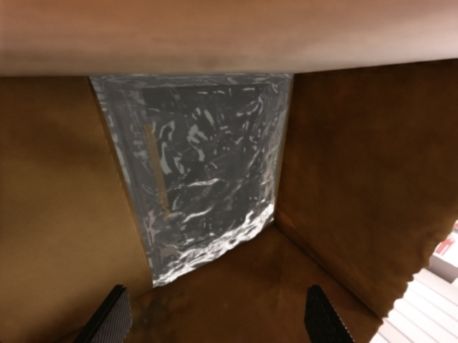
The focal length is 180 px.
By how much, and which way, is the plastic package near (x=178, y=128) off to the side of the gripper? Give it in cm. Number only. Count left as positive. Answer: 3.0
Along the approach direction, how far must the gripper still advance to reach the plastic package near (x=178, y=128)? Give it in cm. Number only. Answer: 6.0
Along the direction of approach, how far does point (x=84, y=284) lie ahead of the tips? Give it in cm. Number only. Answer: 6.6
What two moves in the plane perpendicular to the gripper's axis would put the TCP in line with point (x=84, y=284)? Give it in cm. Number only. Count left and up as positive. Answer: (12.4, -6.1)
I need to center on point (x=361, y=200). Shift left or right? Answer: right
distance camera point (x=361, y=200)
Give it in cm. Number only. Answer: 17.1
